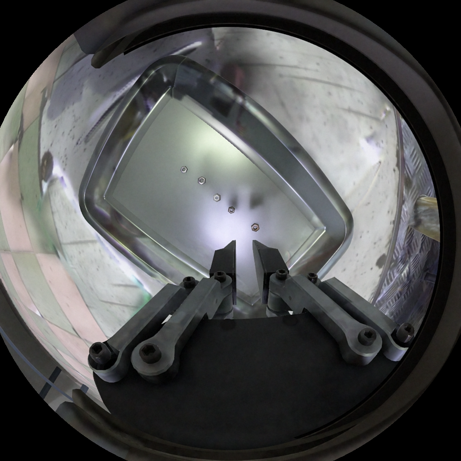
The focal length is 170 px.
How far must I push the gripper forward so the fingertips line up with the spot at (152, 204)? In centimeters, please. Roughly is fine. 6 centimeters
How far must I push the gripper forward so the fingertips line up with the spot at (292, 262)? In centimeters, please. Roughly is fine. 6 centimeters
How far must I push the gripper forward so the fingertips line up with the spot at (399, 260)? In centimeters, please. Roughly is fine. 5 centimeters
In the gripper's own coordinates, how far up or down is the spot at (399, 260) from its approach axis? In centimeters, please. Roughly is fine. 6 centimeters down
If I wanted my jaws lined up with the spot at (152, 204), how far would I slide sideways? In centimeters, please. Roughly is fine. 10 centimeters left
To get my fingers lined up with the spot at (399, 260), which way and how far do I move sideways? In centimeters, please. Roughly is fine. 29 centimeters right
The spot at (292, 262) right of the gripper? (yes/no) yes
